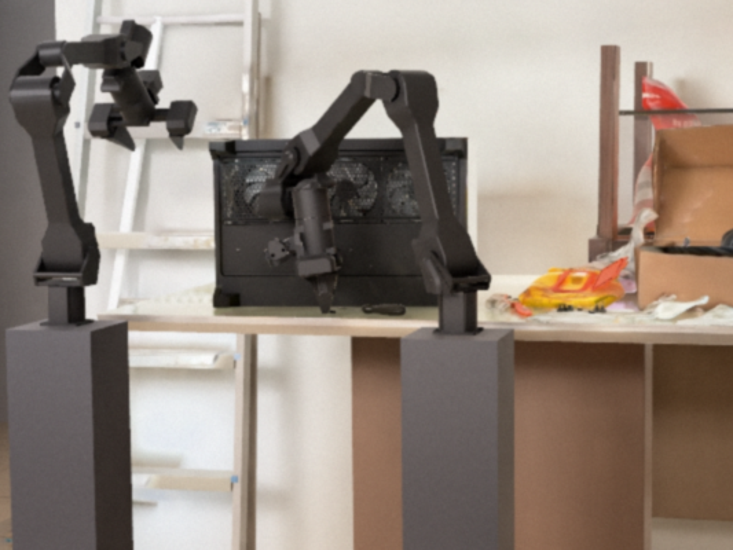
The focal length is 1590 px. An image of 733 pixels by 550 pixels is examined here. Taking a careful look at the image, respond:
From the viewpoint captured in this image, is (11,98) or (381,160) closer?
(11,98)

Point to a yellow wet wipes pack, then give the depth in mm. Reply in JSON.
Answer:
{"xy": [582, 290], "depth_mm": 2631}

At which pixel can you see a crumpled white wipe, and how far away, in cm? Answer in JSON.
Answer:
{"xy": [666, 311], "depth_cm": 244.4}

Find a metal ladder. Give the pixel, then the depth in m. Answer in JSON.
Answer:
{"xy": [158, 358], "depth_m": 3.530}

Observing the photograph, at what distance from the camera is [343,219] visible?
266.5 cm

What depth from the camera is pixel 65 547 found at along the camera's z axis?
8.011ft

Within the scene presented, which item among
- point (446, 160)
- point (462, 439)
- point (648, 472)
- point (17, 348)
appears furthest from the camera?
point (648, 472)

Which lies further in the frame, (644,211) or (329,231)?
(644,211)

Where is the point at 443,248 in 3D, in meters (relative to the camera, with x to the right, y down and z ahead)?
(0.111, -0.039, 2.292)

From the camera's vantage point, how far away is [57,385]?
242.1cm

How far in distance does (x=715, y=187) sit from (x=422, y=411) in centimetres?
84.4

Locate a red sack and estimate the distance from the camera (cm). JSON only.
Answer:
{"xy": [659, 96], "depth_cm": 318.8}

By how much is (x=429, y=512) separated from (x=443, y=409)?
5.99 inches

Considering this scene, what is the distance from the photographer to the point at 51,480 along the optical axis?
2.438 m

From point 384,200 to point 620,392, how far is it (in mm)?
525

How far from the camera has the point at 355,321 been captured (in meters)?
2.507

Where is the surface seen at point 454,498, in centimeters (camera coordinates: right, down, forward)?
(12.6, 31.9, 227.5)

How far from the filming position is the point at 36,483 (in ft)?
8.020

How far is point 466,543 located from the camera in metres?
2.277

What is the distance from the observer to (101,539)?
8.023 feet

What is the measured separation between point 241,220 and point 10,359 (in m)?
0.470
